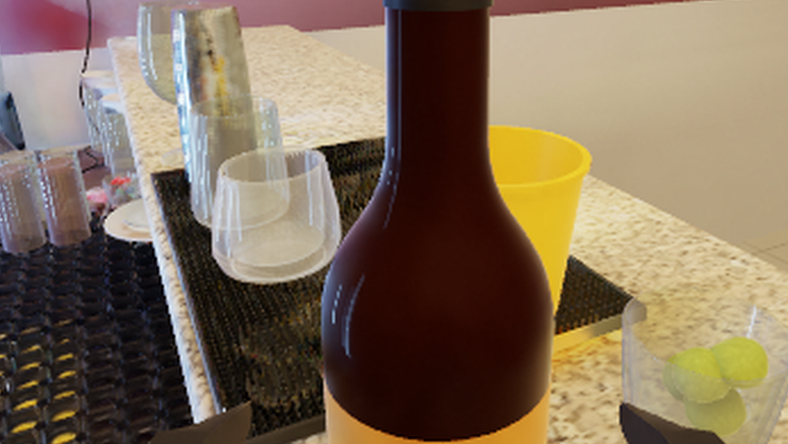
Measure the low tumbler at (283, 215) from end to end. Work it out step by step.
Physical span ≈ 9.6 cm
Endpoints: (211, 215), (338, 215)
Span in pixels = 338 - 211 = 127 px
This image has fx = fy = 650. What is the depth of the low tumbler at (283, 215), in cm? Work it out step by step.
Distance from the camera = focal length * physical span / span in pixels = 650 * 9.6 / 127 = 49.1 cm
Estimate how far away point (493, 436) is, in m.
0.187
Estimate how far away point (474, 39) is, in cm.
17.2
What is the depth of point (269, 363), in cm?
42.2
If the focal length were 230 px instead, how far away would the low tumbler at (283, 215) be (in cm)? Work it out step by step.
Distance from the camera = focal length * physical span / span in pixels = 230 * 9.6 / 127 = 17.4 cm
